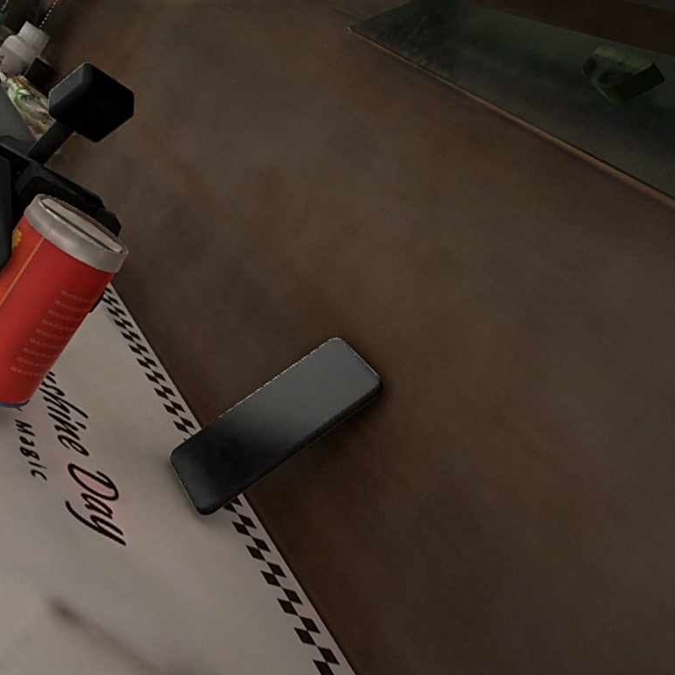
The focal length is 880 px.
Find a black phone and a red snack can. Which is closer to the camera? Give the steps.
Black phone: pixel (315, 381), depth ≈ 66.4 cm
Red snack can: pixel (18, 340), depth ≈ 52.5 cm
Depths: 52.5 < 66.4
Closer to the camera: red snack can
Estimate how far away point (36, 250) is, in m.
0.51
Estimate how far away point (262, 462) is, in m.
0.63
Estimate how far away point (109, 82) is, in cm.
57.8
